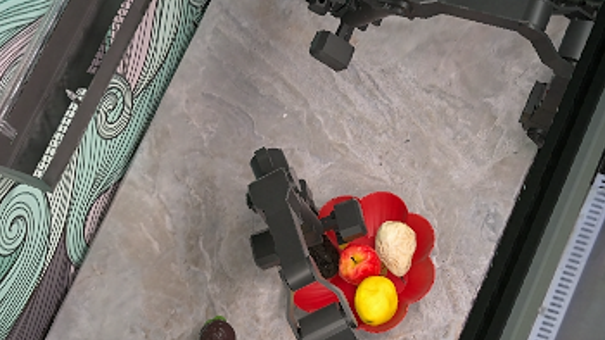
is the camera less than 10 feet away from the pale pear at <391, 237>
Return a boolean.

True

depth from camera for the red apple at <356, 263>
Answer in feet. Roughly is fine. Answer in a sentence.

Along the camera's viewing axis, the red apple at <356, 263> is 7 feet out.

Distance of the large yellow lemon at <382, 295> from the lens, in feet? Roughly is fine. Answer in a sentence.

Seen from the camera, the large yellow lemon at <382, 295> lies at a depth of 7 feet.

